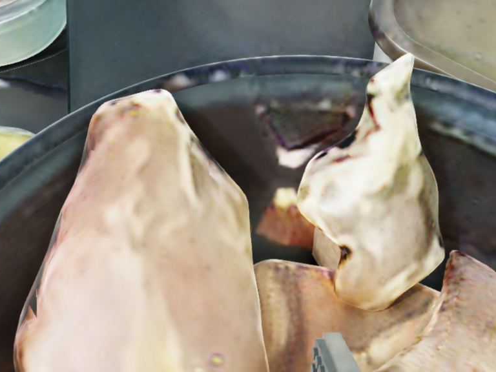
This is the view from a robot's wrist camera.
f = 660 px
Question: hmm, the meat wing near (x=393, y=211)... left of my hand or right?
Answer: Right.

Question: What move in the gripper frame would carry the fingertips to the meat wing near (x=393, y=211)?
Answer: 0.080 m to the right; 0.022 m up; 0.046 m forward.

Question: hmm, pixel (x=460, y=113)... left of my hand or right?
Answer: Right.

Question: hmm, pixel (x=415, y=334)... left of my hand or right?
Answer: Right.

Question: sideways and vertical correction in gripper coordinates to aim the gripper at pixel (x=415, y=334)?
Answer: 0.088 m to the right; 0.018 m down.

